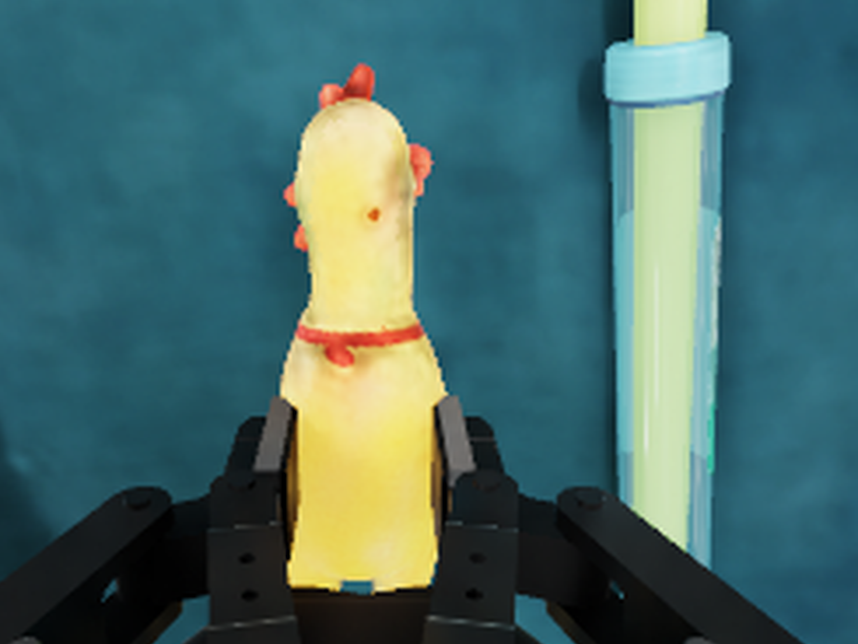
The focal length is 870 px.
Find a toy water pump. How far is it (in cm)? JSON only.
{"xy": [677, 470], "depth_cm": 25.6}
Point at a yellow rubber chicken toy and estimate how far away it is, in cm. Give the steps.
Position in the image: (355, 369)
Edges: (362, 63), (362, 581)
Apparent size = 581 - 63 = 518 px
True size ≈ 11.8 cm
Depth = focal length · true size / apparent size = 870 · 11.8 / 518 = 19.8 cm
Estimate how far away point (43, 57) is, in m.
0.240
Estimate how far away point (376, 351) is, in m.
0.192
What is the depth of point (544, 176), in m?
0.251
